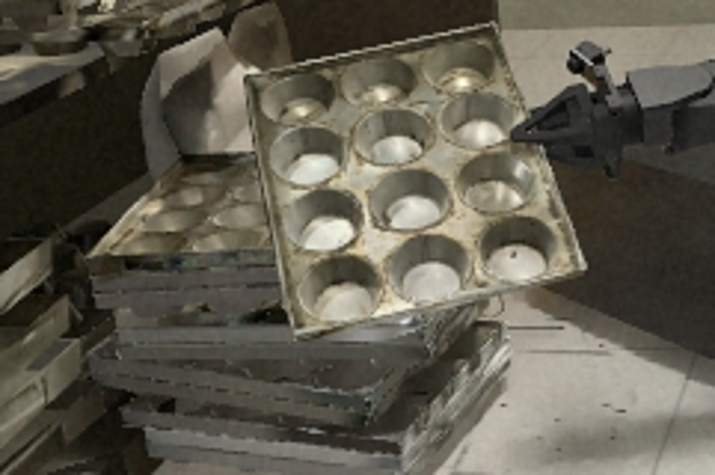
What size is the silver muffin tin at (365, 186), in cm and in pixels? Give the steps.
Real span ≈ 26.9 cm
Opposite edges: (264, 210), (542, 146)
Span in pixels = √((542 − 264)² + (210 − 146)²) = 285 px
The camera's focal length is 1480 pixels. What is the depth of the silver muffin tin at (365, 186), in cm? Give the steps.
Distance = focal length × real span / span in pixels = 1480 × 26.9 / 285 = 139.7 cm
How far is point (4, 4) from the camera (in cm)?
144.2
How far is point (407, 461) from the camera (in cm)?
146.3
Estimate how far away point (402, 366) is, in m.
1.487
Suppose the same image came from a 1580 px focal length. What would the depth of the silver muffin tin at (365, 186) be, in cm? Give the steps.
Distance = focal length × real span / span in pixels = 1580 × 26.9 / 285 = 149.1 cm
